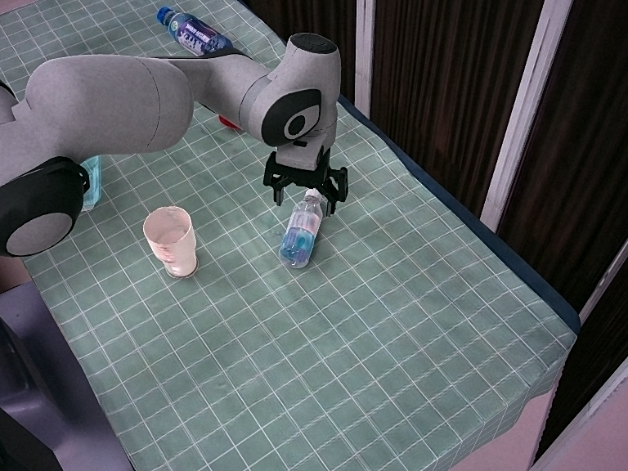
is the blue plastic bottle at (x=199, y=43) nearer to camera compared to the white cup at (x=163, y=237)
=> No
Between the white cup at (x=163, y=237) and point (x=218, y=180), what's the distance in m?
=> About 0.20 metres
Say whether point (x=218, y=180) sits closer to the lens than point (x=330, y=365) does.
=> No
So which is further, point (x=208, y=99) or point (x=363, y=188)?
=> Point (x=363, y=188)
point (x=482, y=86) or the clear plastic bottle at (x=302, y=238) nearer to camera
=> The clear plastic bottle at (x=302, y=238)
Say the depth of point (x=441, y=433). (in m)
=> About 1.06 metres
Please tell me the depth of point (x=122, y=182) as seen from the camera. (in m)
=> About 1.36 metres
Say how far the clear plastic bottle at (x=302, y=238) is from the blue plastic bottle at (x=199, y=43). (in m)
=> About 0.56 metres
